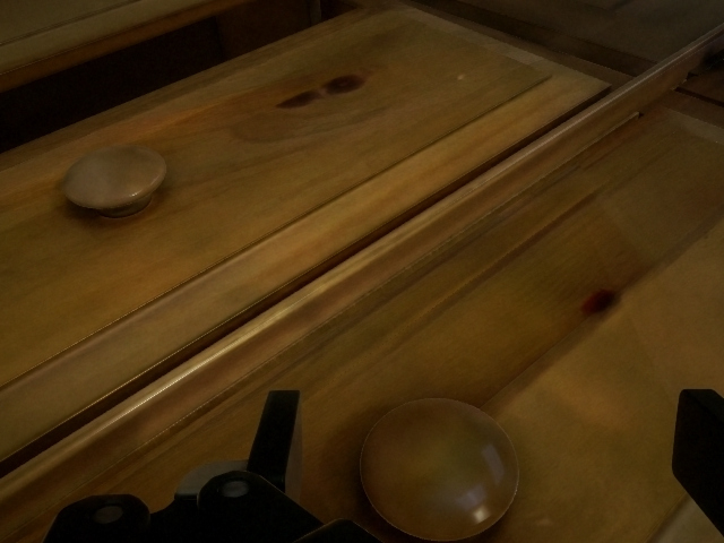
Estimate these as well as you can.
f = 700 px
Q: Check whether the spot at (123, 236) lies at a greater depth than the spot at (657, 84). Return a boolean.
A: false
Q: Check whether the spot at (489, 23) lies at a greater depth than the spot at (697, 55). Return a boolean.
A: true
Q: Check whether the spot at (602, 381) lies at a greater depth than the spot at (571, 250). Return a boolean.
A: false
Q: Estimate how far from the lens the spot at (701, 100) is. (Unit: m) Tell me briefly.
A: Depth: 0.403 m.
Q: Distance between the spot at (602, 381) and the spot at (657, 84) please
(Unit: m) Tell me briefly.
A: My estimate is 0.229 m.
